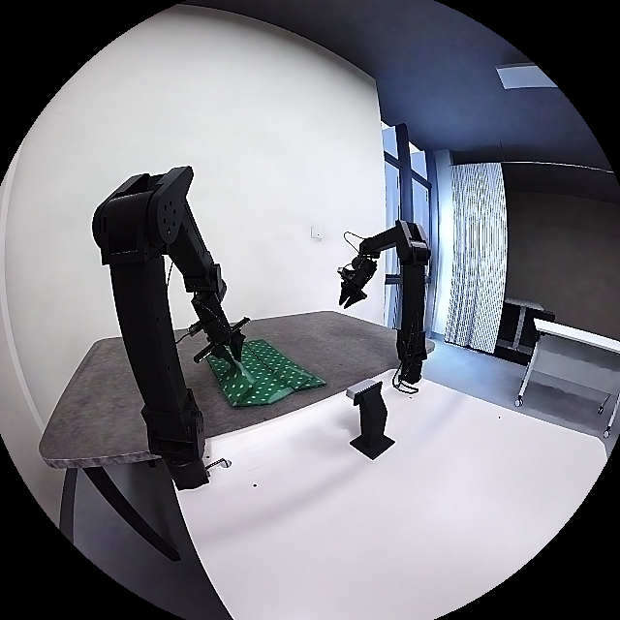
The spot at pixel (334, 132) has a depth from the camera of 1.285 m.
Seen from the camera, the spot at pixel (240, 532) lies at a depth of 0.184 m.
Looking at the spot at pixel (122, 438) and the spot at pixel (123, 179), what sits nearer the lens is the spot at pixel (122, 438).
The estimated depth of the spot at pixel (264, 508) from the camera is 0.230 m.
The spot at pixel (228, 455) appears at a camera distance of 0.325 m.
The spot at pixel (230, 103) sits 0.851 m from the camera.
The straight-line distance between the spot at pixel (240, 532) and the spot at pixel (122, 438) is 0.307 m.
